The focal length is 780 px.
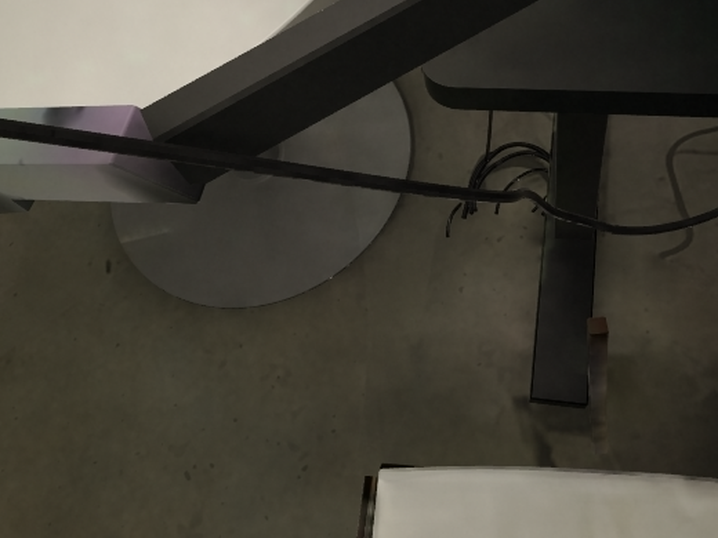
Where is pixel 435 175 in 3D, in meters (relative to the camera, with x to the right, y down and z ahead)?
(0.134, -0.163, 1.354)

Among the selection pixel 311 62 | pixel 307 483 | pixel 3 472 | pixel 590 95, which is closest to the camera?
pixel 311 62

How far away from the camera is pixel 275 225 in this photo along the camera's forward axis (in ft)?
4.529

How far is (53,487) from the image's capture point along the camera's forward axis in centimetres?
129.6

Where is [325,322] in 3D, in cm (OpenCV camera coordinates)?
(-5.6, 8.9, 129.5)

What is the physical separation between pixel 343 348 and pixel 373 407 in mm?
113

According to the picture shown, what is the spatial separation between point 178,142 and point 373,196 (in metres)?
1.126

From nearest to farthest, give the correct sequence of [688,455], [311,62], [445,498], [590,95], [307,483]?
[311,62], [590,95], [445,498], [688,455], [307,483]

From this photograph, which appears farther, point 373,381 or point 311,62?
point 373,381

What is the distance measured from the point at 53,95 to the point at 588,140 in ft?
1.971

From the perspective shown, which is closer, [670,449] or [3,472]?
[670,449]

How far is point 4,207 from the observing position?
0.976ft

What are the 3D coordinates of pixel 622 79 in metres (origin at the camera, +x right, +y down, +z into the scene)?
(0.153, -0.110, 0.446)

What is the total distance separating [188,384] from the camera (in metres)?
1.311

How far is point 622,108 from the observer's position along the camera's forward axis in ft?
1.484

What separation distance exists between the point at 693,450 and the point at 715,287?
251 mm

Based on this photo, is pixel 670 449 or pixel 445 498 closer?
pixel 445 498

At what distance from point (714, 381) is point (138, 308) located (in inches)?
37.55

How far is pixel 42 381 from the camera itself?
1.380 metres

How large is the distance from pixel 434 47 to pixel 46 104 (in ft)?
1.628

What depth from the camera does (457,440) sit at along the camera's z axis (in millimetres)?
1167

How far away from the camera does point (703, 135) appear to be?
126.4 centimetres

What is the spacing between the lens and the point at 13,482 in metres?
1.317
